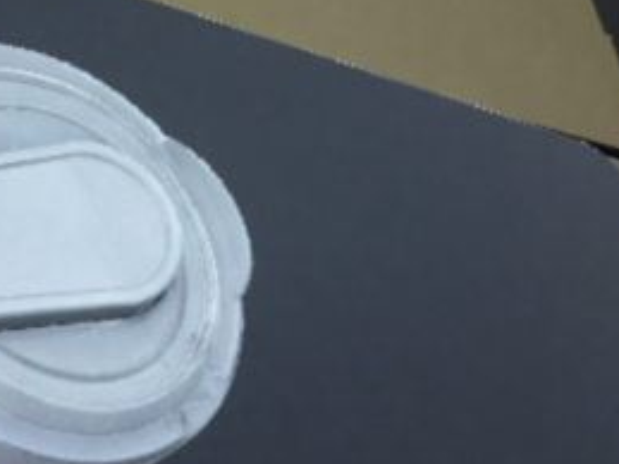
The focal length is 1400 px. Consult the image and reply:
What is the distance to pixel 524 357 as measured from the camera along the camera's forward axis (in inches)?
29.03

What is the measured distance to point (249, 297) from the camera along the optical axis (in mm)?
627

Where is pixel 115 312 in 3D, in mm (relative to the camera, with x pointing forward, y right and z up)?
(246, -34, -14)

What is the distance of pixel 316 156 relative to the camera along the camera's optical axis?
709mm

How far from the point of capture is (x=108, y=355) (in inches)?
9.55

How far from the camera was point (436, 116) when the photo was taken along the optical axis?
0.80 metres

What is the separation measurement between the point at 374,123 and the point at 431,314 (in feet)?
0.37

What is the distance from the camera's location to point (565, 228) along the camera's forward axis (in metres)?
0.82

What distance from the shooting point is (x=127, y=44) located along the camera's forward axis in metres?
0.66

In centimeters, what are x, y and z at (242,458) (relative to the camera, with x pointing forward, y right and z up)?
(57.7, -2.8, -9.2)

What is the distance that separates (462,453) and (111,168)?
43.9 cm

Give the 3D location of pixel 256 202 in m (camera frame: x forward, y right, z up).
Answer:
(0.662, -0.025, 0.014)

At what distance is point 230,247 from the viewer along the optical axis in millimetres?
277

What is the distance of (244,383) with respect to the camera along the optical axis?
0.60m
